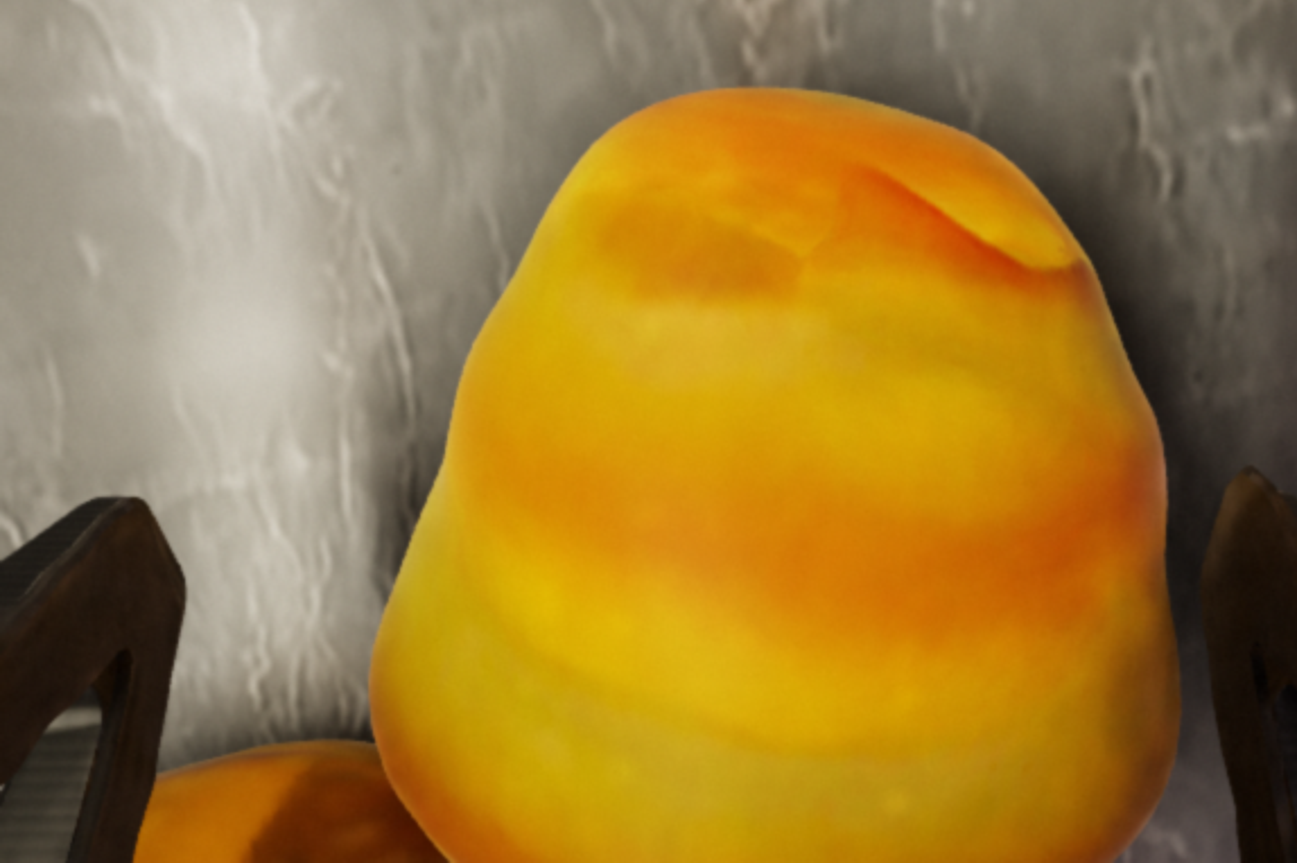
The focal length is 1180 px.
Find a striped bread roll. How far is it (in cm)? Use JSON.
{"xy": [712, 486], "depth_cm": 7.8}
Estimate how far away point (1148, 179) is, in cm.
11.7
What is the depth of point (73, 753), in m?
0.093
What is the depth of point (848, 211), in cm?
8.2
